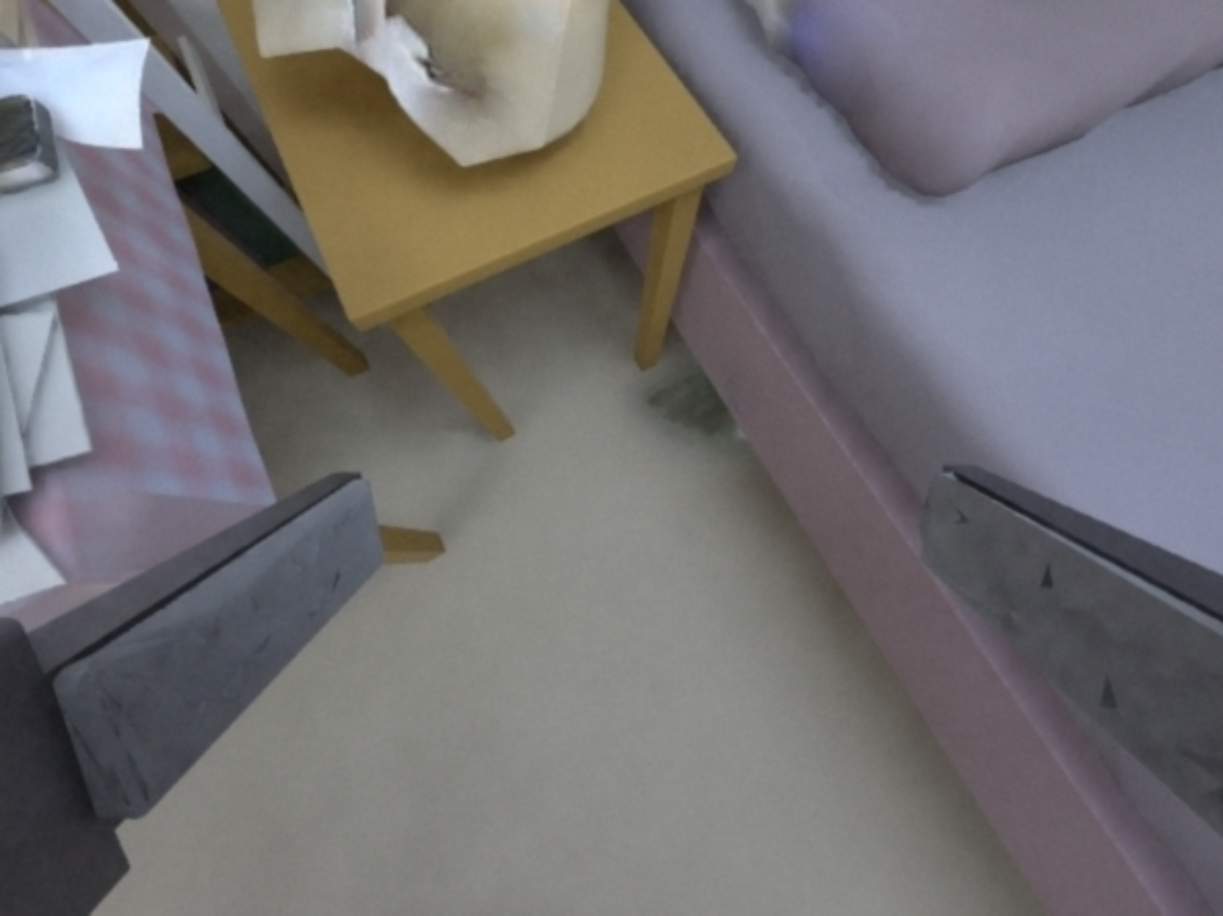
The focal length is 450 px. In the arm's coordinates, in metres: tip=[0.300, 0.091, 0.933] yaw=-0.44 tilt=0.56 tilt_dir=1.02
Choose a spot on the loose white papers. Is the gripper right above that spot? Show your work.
Loose white papers: pixel (27, 225)
Spot straight below the gripper: (609, 552)
Error right in the image ≈ -0.355 m
Error up in the image ≈ 0.189 m
Image right, in the arm's axes = (cos(yaw), sin(yaw)) = (cos(-0.44), sin(-0.44)) = (0.905, -0.426)
Image up, in the arm's axes = (-sin(yaw), cos(yaw)) = (0.426, 0.905)
Move = error right × image right + error up × image up = -0.355 × (0.905, -0.426) + 0.189 × (0.426, 0.905) = (-0.241, 0.322) m
Target = tip + move = (0.300, 0.091) + (-0.241, 0.322) = (0.059, 0.413) m
Distance to move = √((-0.241)² + 0.322²) = 0.402 m
Lined up (within 0.02 m)? 0.402 ≥ 0.02, so no
